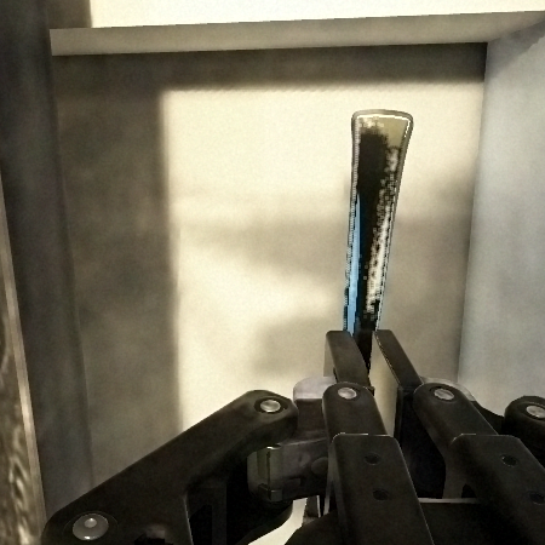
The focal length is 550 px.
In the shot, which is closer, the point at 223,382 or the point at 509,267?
the point at 509,267

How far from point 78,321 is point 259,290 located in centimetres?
15.2

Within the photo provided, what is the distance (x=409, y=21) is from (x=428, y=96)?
9.4cm

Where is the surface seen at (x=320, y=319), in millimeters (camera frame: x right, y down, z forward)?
(29, 28, 337)

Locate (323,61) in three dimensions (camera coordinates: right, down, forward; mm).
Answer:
(28, -115, 293)

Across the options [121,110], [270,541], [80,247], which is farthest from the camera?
[270,541]

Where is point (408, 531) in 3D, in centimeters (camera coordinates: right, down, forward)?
(1.9, 3.7, 8.0)

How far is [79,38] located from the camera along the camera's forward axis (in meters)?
0.23

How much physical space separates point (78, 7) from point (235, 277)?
6.95 inches

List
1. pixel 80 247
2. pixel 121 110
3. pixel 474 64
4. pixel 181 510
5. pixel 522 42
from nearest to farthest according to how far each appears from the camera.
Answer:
pixel 181 510
pixel 522 42
pixel 474 64
pixel 121 110
pixel 80 247

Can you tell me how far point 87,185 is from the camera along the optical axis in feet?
1.06

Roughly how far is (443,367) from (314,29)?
0.21 m

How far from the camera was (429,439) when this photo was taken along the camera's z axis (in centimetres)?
12.5

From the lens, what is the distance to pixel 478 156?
0.982 feet

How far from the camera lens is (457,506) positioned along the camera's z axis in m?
0.10

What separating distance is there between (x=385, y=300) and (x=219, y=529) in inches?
9.47

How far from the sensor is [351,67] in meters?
0.29

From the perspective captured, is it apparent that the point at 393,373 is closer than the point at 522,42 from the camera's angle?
Yes

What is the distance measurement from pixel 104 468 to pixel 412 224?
0.872 ft

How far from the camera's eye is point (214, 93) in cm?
30.3

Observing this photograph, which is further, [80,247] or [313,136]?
[80,247]

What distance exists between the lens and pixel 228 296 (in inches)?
13.31

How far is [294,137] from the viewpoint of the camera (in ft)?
1.01
